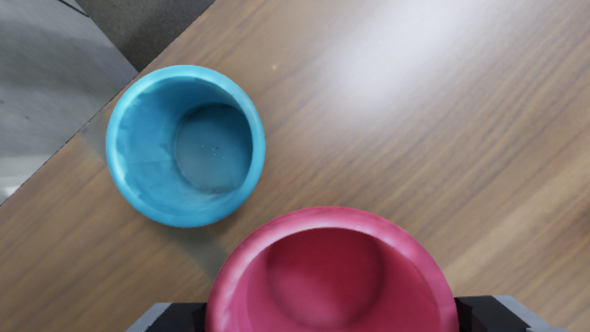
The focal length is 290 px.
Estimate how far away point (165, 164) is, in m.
0.166
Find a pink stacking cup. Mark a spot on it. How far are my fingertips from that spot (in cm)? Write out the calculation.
Where the fingertips would meet: pixel (328, 320), depth ~ 8.4 cm
Pink stacking cup: pixel (270, 331), depth ~ 10.7 cm
Ahead = object depth - fingertip depth = 10.7 - 8.4 = 2.3 cm
Right of the fingertips ~ -2.0 cm
Down from the fingertips ~ 1.7 cm
Straight-line distance = sqrt(ahead**2 + right**2 + down**2) = sqrt(2.3**2 + (-2.0)**2 + 1.7**2) = 3.5 cm
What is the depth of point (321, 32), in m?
0.171
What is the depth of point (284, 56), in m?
0.173
